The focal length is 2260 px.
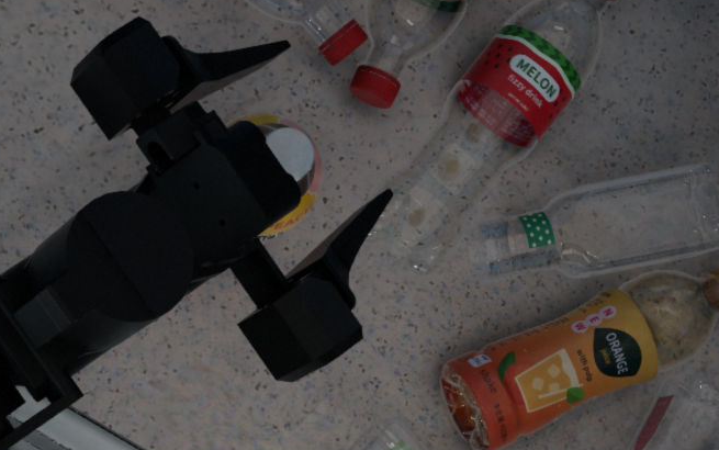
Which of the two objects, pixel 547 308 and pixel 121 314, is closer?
pixel 121 314

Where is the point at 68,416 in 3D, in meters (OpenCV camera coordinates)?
(-0.177, 0.116, 1.370)

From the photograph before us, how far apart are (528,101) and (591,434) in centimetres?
21.8

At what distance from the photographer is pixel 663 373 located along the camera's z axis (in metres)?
1.46

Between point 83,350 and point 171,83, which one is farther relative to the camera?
point 171,83

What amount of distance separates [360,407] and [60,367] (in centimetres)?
44.3

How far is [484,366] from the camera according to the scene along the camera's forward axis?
1370 mm

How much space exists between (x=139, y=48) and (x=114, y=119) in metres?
0.04

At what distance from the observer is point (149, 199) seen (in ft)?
3.16

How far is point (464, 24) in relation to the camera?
1456 mm

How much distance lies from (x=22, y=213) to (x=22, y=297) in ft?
1.28

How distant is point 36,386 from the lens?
980 mm

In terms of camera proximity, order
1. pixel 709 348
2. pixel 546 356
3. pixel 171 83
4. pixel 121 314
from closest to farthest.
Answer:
pixel 121 314 → pixel 171 83 → pixel 546 356 → pixel 709 348

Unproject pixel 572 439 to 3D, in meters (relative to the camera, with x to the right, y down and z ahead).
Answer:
(0.134, 0.136, 1.435)

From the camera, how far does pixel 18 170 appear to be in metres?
1.37

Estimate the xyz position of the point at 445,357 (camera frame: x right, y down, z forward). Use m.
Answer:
(0.054, 0.083, 1.422)

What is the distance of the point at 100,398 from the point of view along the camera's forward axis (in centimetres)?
136.3

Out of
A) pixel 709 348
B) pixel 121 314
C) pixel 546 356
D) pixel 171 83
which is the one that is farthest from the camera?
pixel 709 348

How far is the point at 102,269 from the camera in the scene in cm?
94.6

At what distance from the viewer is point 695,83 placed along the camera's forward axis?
149.1 cm

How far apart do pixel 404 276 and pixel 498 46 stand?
0.15m

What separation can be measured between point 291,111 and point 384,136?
6.2 centimetres

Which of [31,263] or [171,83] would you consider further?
[171,83]
